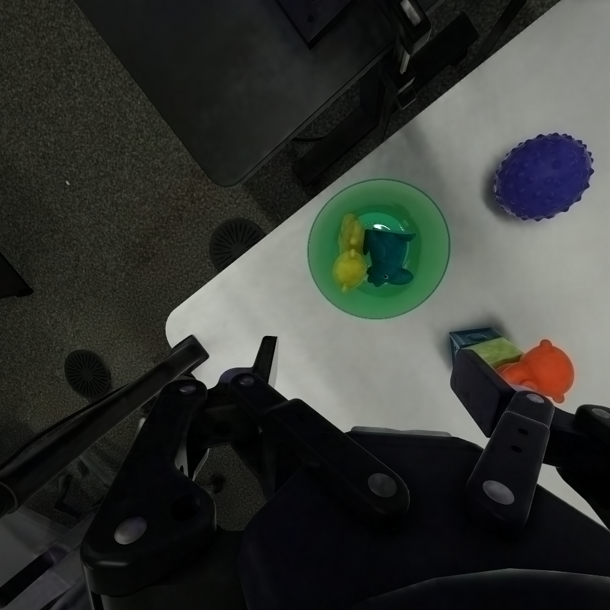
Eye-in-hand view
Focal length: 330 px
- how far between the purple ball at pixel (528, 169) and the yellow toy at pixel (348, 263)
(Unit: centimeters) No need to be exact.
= 20
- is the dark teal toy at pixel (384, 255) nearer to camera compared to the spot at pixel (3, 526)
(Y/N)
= Y
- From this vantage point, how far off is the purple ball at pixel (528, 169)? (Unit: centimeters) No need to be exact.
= 32
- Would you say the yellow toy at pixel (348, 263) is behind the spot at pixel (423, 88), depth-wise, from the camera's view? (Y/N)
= N
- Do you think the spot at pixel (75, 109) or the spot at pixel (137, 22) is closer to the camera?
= spot at pixel (137, 22)
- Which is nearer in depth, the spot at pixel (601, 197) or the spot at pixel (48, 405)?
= spot at pixel (601, 197)
